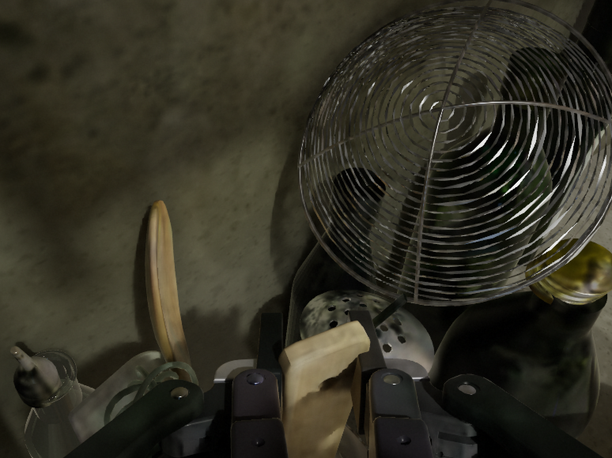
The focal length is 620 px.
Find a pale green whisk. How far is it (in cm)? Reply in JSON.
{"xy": [149, 381], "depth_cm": 23.0}
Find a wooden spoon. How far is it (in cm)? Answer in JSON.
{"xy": [158, 310], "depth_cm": 24.3}
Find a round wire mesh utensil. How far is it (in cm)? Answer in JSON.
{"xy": [595, 227], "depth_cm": 25.0}
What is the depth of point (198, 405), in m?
0.153
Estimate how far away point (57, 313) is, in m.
0.283
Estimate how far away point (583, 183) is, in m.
0.242
